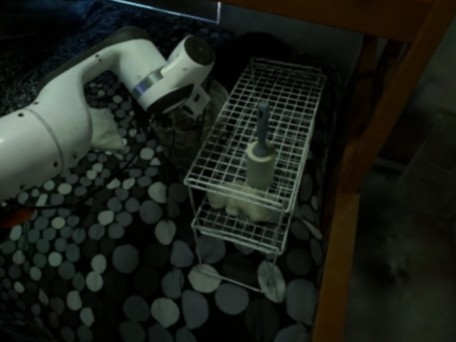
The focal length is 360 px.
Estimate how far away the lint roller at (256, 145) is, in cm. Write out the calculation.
Real size ≈ 5.2 cm
Opposite edges: (248, 145), (272, 145)
Size in pixels = 272 - 248 = 24 px
Distance from the camera = focal length × real size / size in pixels = 360 × 5.2 / 24 = 78.0 cm
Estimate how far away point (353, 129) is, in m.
1.281
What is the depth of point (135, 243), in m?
1.086
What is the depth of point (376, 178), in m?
2.331
